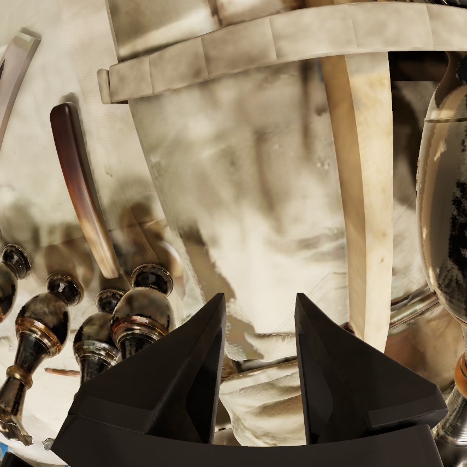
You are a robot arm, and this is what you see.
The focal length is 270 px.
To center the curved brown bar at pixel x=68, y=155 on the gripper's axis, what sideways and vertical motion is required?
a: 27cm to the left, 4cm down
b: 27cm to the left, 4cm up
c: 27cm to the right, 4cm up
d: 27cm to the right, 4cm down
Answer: b: 27cm to the left, 4cm up
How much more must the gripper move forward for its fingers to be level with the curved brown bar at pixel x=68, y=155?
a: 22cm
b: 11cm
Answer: a: 22cm
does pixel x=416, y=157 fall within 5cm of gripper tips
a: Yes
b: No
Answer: b: No
